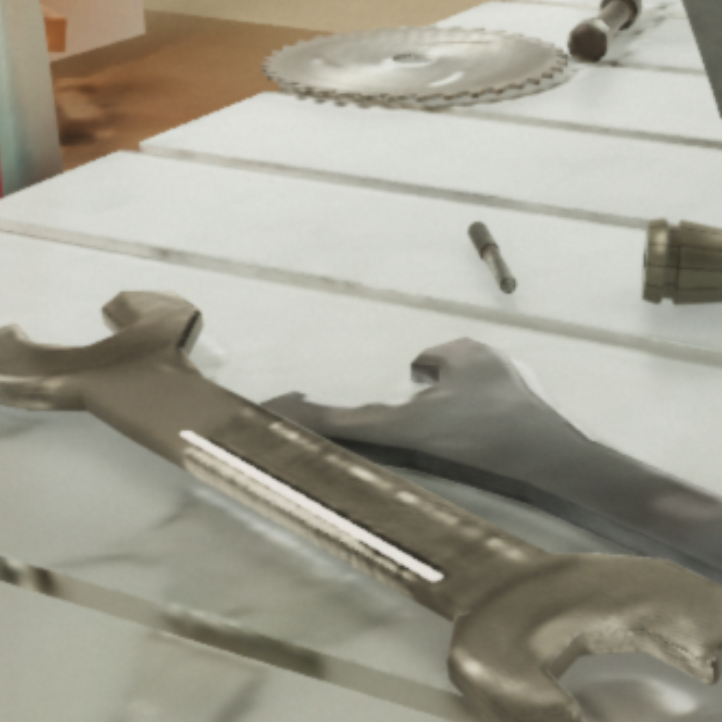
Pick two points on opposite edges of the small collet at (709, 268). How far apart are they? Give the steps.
Real size: about 2.0 cm
Edges: (706, 304), (714, 226)
Apparent size = sqrt((714 - 706)^2 + (304 - 226)^2) = 78 px
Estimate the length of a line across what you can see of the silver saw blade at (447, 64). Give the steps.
Real size: about 11.7 cm
Edges: (261, 64), (567, 64)
Apparent size = 567 - 261 = 306 px
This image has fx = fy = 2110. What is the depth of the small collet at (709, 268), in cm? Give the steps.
Depth = focal length * real size / apparent size = 2110 * 2.0 / 78 = 54.1 cm
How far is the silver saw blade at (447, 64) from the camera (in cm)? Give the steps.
Depth = focal length * real size / apparent size = 2110 * 11.7 / 306 = 80.7 cm
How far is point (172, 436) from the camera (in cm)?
47.1
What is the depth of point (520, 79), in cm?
78.1
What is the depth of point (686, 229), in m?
0.551
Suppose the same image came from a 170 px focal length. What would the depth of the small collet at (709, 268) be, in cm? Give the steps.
Depth = focal length * real size / apparent size = 170 * 2.0 / 78 = 4.4 cm
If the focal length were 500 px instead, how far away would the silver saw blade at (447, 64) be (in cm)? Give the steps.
Depth = focal length * real size / apparent size = 500 * 11.7 / 306 = 19.1 cm
